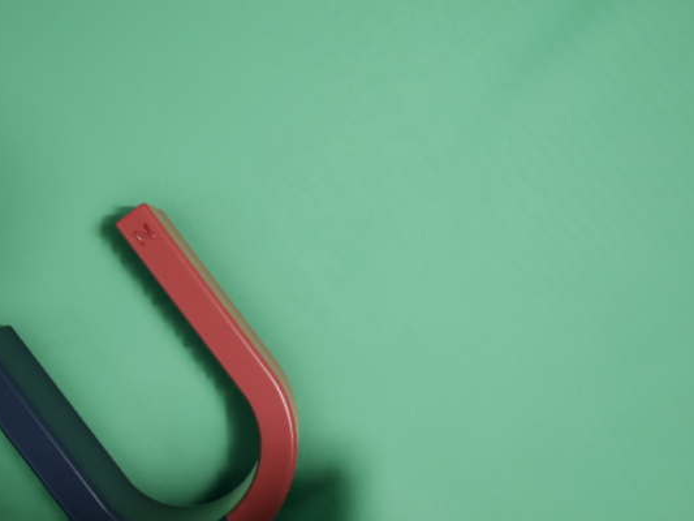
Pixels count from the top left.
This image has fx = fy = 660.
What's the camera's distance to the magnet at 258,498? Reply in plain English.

Around 6.2 inches.

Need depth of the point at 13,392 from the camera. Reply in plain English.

That's 6.1 inches.

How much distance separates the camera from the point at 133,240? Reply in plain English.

6.2 inches.

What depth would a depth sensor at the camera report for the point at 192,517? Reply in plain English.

I'd estimate 6.5 inches.

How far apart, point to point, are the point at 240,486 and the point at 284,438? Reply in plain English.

Straight line: 1.1 inches.

